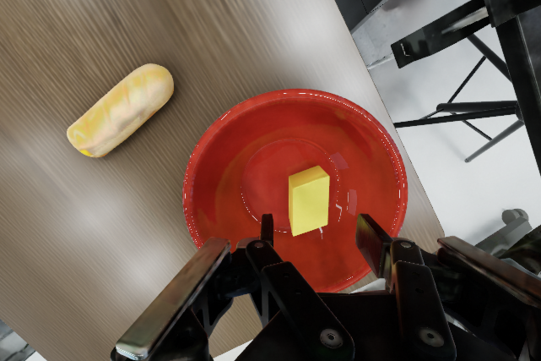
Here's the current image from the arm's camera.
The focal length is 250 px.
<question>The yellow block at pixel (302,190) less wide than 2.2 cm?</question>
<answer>no</answer>
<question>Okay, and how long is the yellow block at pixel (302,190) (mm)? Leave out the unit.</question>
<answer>53</answer>
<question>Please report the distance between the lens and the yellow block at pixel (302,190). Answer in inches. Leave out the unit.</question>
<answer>7.3</answer>
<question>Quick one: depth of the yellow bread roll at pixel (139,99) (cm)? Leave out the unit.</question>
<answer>18.9</answer>
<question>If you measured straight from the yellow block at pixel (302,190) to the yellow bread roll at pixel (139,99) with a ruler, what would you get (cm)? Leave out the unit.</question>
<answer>14.0</answer>
